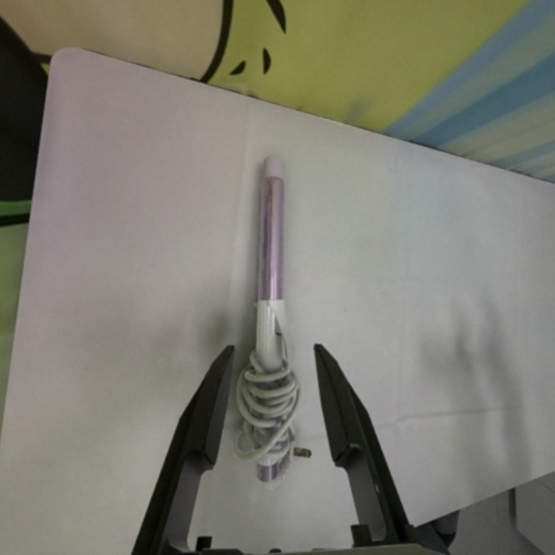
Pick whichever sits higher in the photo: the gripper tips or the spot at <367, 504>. the gripper tips
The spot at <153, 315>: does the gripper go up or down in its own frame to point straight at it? down
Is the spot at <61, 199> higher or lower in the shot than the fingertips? higher
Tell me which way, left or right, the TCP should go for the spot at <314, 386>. right
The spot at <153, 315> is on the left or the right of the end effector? left
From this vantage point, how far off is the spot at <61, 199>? 17.8 centimeters
